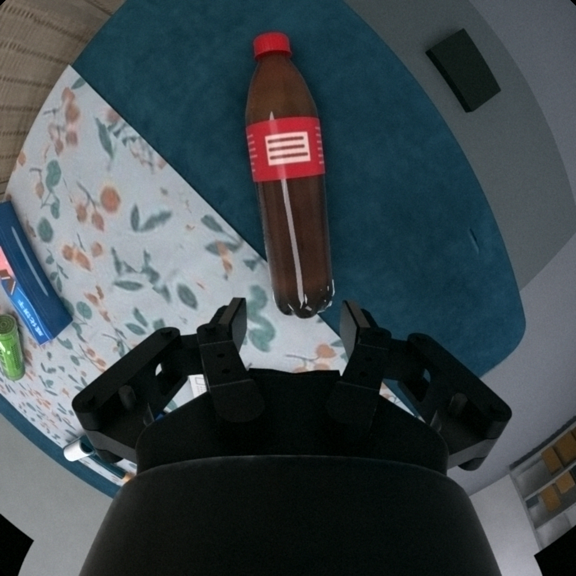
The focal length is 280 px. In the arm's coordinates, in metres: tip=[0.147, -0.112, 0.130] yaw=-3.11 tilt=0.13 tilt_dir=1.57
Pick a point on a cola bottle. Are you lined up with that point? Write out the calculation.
Cola bottle: at (309, 288)
Going straight down, the gripper lands at: (294, 267)
Error right in the picture ≈ 0.012 m
Error up in the picture ≈ -0.019 m
Picture right, in the arm's axes = (cos(yaw), sin(yaw)) = (cos(-3.11), sin(-3.11)) = (-1.000, -0.032)
Picture up, in the arm's axes = (-sin(yaw), cos(yaw)) = (0.032, -1.000)
Move = error right * picture right + error up * picture up = 0.012 * (-1.000, -0.032) + (-0.019) * (0.032, -1.000) = (-0.013, 0.019) m
New position = tip + move = (0.147, -0.112) + (-0.013, 0.019) = (0.134, -0.093) m
Distance to move = sqrt((-0.013)^2 + 0.019^2) = 0.023 m
Lined up (within 0.02 m)? 0.023 >= 0.02, so no
